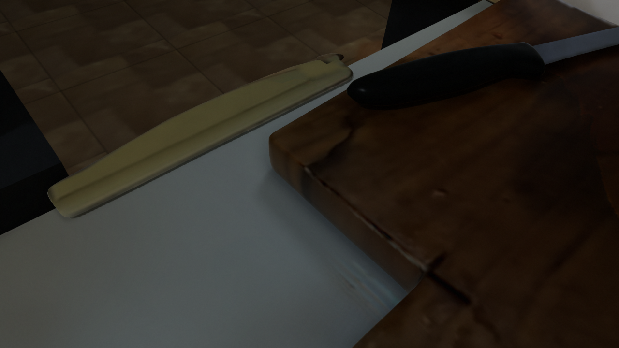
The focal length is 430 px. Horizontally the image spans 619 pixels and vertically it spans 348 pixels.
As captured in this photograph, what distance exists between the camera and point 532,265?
0.190 meters

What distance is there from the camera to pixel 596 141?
24.9 cm

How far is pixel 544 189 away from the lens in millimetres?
221

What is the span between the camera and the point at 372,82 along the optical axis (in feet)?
0.787

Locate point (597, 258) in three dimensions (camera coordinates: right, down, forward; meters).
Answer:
(0.129, 0.038, 0.195)

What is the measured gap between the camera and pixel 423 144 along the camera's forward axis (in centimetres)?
23.7

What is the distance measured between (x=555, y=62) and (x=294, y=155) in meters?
0.206

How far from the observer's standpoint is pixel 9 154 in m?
0.254

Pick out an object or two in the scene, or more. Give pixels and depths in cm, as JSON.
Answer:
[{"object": "black handled knife", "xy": [382, 85], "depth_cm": 23.9}]

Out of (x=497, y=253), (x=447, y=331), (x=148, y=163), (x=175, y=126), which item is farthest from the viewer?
(x=175, y=126)

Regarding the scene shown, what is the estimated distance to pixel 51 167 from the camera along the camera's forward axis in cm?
25.1

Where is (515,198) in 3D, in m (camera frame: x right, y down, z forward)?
(0.103, 0.012, 0.215)

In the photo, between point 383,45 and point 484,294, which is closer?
point 484,294

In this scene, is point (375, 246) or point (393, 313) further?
point (375, 246)

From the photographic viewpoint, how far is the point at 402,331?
0.547 ft

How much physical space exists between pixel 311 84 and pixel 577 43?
19.2 centimetres

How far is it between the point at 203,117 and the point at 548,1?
0.301 meters

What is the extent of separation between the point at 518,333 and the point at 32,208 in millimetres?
267
